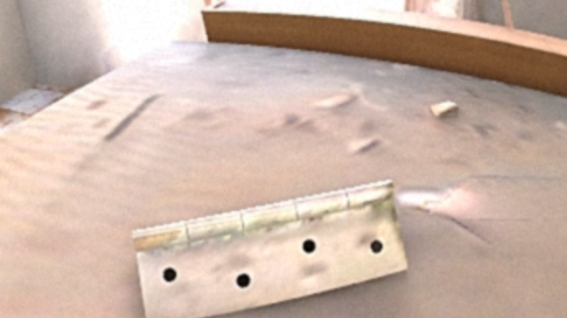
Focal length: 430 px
Query: In the real world, how wide is the metal door hinge (m)? Tell me briefly.
Result: It's about 0.035m across.
Query: Please tell me how long the metal door hinge is. I need it in m. Tell me briefly.
Result: That's around 0.098m.
Query: Checking: how far is the long wooden board at pixel (238, 23) from the metal door hinge at pixel (342, 252) (m)? Tell me briefly.
Result: About 0.303m apart.
Query: What depth would a depth sensor at the camera report for the long wooden board at pixel (238, 23) (m)? Tell me briefly.
Result: I'd estimate 0.395m.
